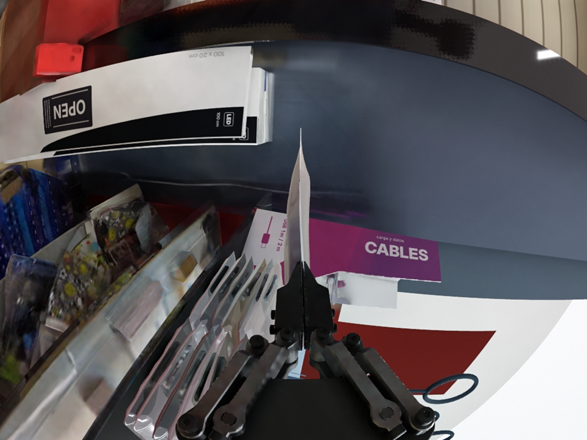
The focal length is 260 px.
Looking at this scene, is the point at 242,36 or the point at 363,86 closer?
the point at 242,36

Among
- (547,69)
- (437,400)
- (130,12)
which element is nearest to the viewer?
(547,69)

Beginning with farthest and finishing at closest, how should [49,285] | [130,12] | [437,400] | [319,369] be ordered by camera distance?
[437,400], [130,12], [49,285], [319,369]

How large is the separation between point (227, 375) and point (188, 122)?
59.3 centimetres

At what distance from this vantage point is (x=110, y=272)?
72.7 centimetres

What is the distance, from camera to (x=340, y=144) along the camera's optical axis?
69.4 cm

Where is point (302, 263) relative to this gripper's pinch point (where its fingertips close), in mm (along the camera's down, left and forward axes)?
(0, -1, -11)

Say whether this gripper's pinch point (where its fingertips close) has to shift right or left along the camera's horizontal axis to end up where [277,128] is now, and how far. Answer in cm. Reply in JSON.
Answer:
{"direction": "left", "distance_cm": 4.9}

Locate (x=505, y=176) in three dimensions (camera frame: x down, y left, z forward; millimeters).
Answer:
(-135, -656, 614)

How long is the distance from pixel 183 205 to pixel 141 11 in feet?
2.300

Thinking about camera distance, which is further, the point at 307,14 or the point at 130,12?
the point at 130,12

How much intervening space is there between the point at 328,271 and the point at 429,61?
0.605 metres

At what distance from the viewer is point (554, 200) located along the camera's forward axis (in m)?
0.590

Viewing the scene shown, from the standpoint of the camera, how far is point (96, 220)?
0.671m

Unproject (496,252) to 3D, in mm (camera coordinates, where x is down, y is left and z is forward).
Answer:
(128, -785, 797)

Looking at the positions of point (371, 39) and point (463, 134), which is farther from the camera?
point (463, 134)

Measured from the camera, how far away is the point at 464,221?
70.8 centimetres

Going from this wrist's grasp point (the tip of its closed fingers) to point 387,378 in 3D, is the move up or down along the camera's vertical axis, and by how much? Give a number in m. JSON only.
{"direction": "down", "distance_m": 0.031}

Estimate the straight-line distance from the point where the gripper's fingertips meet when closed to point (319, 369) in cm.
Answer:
7.7

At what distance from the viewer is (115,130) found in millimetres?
540

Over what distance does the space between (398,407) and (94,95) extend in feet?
2.609

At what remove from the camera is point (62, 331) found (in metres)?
0.478

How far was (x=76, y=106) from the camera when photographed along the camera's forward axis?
19.32 inches

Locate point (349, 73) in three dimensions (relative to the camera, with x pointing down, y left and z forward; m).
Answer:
(-0.387, -0.148, 0.603)

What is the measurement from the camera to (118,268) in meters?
0.717

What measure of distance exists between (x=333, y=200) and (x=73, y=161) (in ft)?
3.936

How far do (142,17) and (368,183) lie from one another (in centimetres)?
88.8
